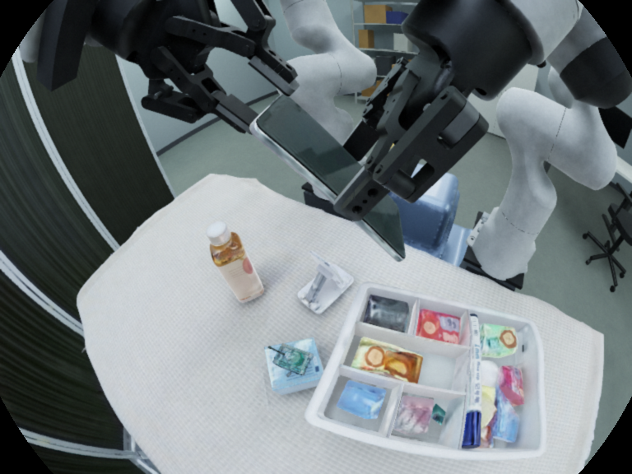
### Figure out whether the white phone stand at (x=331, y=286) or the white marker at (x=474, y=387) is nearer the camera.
The white marker.

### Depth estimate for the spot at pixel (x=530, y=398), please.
129 mm.

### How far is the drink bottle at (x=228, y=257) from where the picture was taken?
383 mm.

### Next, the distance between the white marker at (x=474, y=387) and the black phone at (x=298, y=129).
252 mm.

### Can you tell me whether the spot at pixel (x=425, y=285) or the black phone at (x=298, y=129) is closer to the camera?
The black phone at (x=298, y=129).

